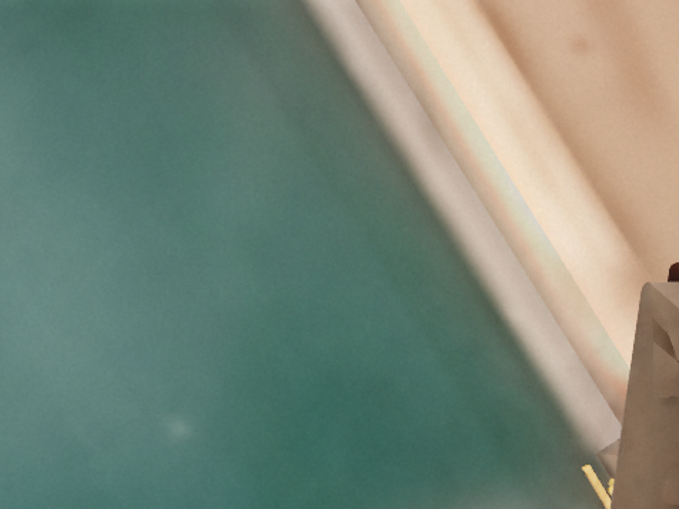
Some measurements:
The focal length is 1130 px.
Prompt: How far are the pincers' tips from the spot at pixel (605, 265)? Give it in meters. A rough figure will do.
Response: Approx. 0.19 m.

